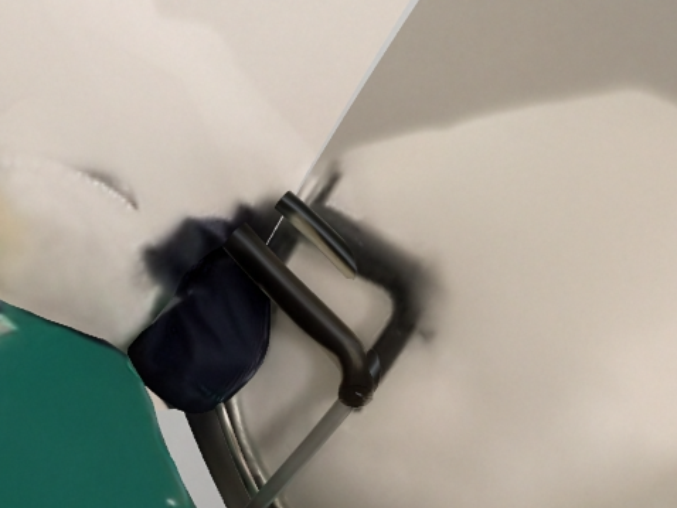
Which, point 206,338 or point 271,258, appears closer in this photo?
point 271,258

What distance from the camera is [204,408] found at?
359mm

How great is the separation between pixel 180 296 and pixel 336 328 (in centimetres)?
15.6

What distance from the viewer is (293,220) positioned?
1.078 ft

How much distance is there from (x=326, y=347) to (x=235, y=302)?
102 millimetres

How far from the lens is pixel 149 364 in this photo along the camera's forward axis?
12.55 inches

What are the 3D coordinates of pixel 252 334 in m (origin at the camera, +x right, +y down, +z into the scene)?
(-0.084, 0.081, 0.362)

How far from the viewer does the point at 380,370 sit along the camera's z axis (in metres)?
0.298

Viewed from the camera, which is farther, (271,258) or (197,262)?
(197,262)

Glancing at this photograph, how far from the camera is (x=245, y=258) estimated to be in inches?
12.28

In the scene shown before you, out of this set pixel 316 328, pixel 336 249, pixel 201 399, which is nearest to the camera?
pixel 316 328

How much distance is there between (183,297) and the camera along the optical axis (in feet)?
1.125

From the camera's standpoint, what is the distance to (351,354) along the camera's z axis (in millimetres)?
301

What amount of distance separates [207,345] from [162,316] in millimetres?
53

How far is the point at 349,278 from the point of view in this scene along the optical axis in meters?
0.330

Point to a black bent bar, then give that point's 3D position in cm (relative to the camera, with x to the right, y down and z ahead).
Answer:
[332,337], at (-0.5, 6.9, 30.6)

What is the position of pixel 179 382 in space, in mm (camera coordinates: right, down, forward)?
(-153, 128, 332)

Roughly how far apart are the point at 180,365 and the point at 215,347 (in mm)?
40
